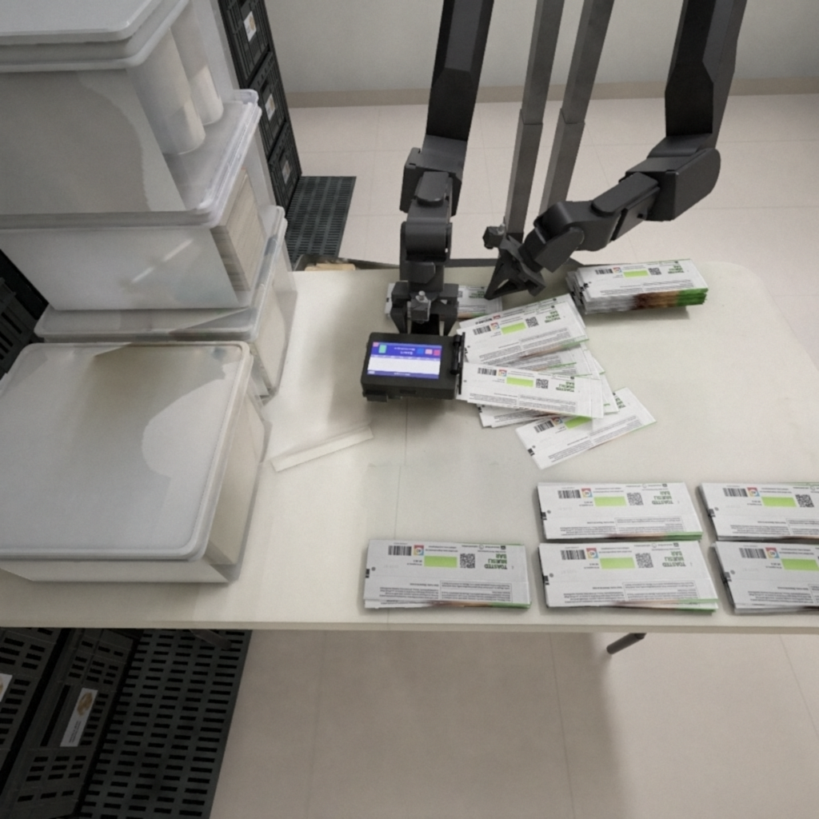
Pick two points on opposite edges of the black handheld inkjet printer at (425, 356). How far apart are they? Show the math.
Actual span ≈ 15.4 cm
Edges: (364, 359), (464, 355)
Apparent span = √((464 - 364)² + (359 - 355)²) = 100 px
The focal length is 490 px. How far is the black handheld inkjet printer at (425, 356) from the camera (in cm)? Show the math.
Depth = focal length × actual span / apparent span = 490 × 15.4 / 100 = 75.5 cm
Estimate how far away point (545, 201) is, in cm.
130.7
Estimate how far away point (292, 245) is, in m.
2.280
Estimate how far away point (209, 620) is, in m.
0.632
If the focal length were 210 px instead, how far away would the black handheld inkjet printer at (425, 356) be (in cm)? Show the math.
Depth = focal length × actual span / apparent span = 210 × 15.4 / 100 = 32.3 cm
